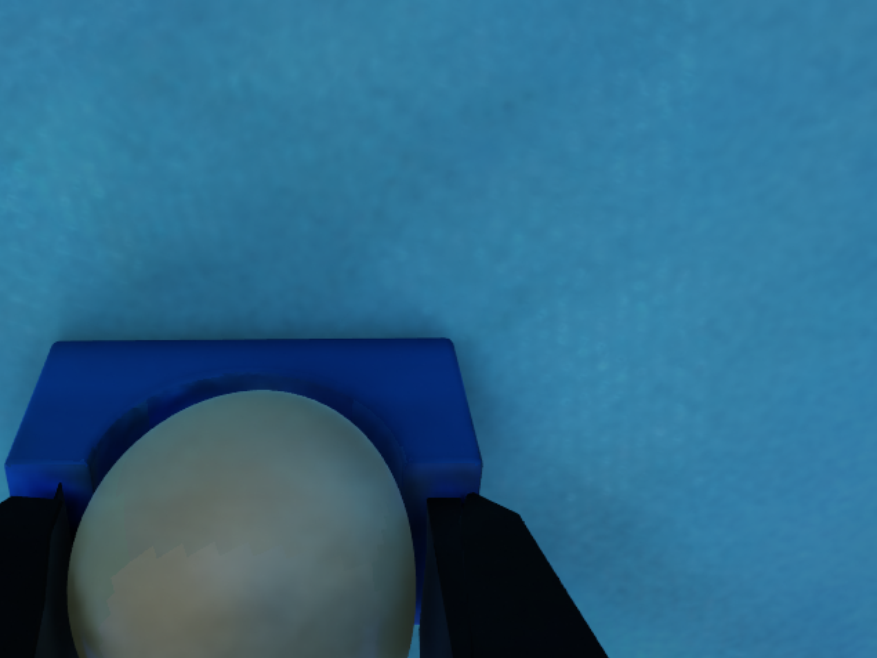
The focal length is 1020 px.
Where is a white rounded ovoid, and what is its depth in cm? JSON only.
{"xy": [272, 610], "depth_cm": 10.2}
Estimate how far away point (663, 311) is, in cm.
14.7
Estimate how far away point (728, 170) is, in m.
0.136
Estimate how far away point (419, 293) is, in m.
0.146
